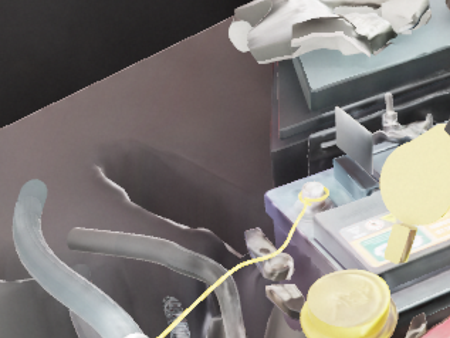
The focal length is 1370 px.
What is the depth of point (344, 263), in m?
0.954
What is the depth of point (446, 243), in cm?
94.7
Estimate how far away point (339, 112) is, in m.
1.018
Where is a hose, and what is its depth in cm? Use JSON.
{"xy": [85, 300], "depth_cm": 95.2}
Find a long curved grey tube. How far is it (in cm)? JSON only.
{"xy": [144, 250], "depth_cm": 101.0}
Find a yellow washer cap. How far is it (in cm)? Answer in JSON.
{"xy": [426, 179], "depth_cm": 87.6}
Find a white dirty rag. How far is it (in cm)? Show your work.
Location: (398, 10)
Edges: (228, 29), (431, 16)
Span in the image = √((431 - 228)² + (29 - 16)²) = 203 px
True span ≈ 16.9 cm
Depth = focal length × true span / span in the image = 1370 × 16.9 / 203 = 114.1 cm
